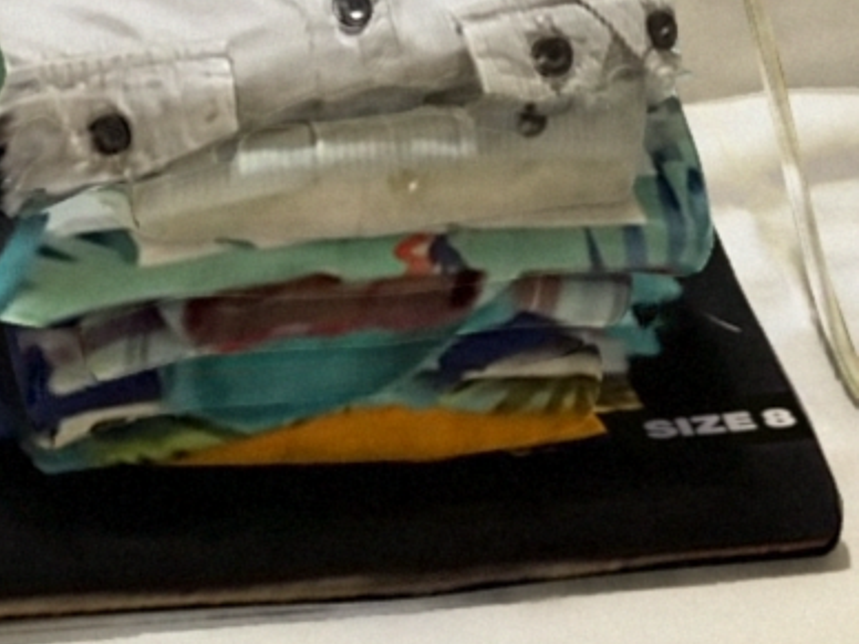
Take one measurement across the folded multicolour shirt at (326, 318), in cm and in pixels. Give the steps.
True size ~ 17.8 cm
Edge pixels: (79, 345), (633, 286)
Apparent size = sqrt((633 - 79)**2 + (345 - 286)**2) = 557 px
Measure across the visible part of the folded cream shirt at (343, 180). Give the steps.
True size ~ 16.2 cm
Edge pixels: (133, 216), (643, 129)
Apparent size = sqrt((643 - 133)**2 + (216 - 129)**2) = 517 px
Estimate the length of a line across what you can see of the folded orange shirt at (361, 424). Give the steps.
True size ~ 14.9 cm
Edge pixels: (152, 464), (601, 379)
Apparent size = sqrt((601 - 152)**2 + (464 - 379)**2) = 457 px
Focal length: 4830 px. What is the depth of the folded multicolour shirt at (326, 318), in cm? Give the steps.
Depth = focal length * true size / apparent size = 4830 * 17.8 / 557 = 154.4 cm
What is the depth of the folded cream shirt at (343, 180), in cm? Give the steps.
Depth = focal length * true size / apparent size = 4830 * 16.2 / 517 = 151.3 cm
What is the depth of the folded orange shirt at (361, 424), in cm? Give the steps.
Depth = focal length * true size / apparent size = 4830 * 14.9 / 457 = 157.5 cm
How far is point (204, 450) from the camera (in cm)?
154.2
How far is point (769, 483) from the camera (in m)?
1.559
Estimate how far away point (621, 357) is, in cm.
160.2
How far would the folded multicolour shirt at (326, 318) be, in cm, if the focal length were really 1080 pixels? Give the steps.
Depth = focal length * true size / apparent size = 1080 * 17.8 / 557 = 34.5 cm
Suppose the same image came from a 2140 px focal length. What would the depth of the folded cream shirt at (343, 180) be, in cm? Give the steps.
Depth = focal length * true size / apparent size = 2140 * 16.2 / 517 = 67.1 cm
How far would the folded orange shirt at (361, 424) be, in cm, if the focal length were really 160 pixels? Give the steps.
Depth = focal length * true size / apparent size = 160 * 14.9 / 457 = 5.2 cm
